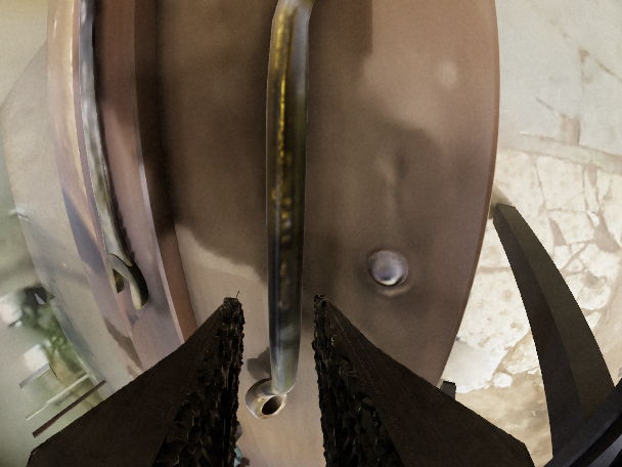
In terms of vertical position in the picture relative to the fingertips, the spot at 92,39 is further up.
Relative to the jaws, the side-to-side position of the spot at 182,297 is 56 mm to the left.
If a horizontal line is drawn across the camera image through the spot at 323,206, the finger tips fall below it.
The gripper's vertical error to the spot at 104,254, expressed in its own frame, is 24 mm down.
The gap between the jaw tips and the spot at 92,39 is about 157 mm.
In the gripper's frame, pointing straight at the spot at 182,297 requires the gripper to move down.
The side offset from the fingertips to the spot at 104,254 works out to 117 mm to the left.
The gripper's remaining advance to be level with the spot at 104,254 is 77 mm.
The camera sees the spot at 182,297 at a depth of 162 mm.
